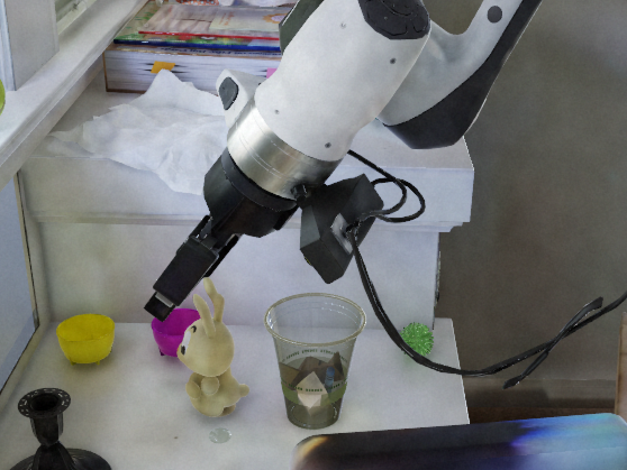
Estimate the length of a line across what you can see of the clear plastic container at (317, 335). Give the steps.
True span ≈ 12.8 cm
Edges: (308, 292), (339, 419)
Span in pixels = √((339 - 308)² + (419 - 292)²) = 131 px
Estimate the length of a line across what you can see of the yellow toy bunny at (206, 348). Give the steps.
True span ≈ 5.4 cm
Edges: (177, 357), (233, 341)
Span in pixels = √((233 - 177)² + (357 - 341)²) = 58 px
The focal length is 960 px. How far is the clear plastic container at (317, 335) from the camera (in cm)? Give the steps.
Distance = focal length · true span / span in pixels = 960 · 12.8 / 131 = 93.8 cm
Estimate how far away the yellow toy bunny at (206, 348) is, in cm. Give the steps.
Distance = focal length · true span / span in pixels = 960 · 5.4 / 58 = 89.4 cm
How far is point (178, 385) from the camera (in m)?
0.99
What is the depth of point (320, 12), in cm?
70.6
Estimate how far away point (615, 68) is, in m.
2.08
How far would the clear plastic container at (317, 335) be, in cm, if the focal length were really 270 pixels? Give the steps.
Distance = focal length · true span / span in pixels = 270 · 12.8 / 131 = 26.4 cm
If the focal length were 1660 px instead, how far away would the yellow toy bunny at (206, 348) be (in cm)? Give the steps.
Distance = focal length · true span / span in pixels = 1660 · 5.4 / 58 = 154.6 cm
